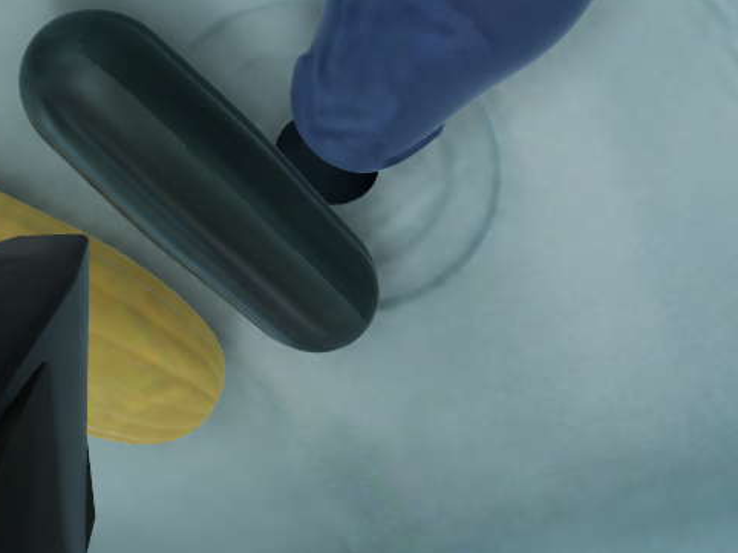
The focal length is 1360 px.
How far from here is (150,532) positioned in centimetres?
28.8

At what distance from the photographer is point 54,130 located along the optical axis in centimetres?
20.0

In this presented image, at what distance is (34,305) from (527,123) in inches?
5.76

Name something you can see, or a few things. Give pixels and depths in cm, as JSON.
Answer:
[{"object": "dark green cucumber", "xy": [135, 149], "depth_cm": 20.0}]

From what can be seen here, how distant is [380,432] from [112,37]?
0.098 m

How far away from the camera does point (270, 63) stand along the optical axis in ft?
0.712

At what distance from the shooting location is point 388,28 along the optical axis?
17.3 centimetres

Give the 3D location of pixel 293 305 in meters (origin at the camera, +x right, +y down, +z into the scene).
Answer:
(-0.012, 0.005, 0.217)

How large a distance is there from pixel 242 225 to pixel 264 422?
65 mm

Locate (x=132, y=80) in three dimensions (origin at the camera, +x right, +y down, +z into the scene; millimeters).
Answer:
(-34, -28, 197)

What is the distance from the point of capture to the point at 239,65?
0.217m

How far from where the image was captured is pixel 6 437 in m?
0.068

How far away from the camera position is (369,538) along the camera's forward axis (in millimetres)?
278

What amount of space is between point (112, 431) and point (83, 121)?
61 mm

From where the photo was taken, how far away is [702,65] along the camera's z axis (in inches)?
7.96
